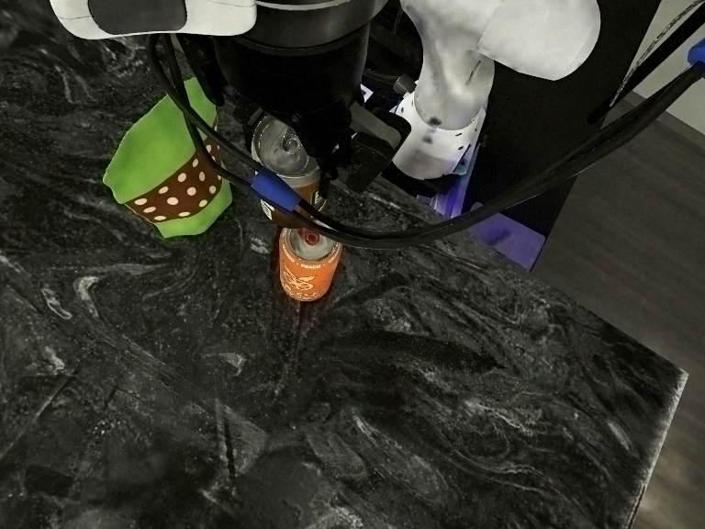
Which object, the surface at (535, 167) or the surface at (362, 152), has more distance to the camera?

the surface at (535, 167)

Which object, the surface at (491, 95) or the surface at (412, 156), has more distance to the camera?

the surface at (491, 95)

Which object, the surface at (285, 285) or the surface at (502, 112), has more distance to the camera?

the surface at (502, 112)

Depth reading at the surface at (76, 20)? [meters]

0.16 m

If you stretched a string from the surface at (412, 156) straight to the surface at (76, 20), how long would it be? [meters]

0.73 m

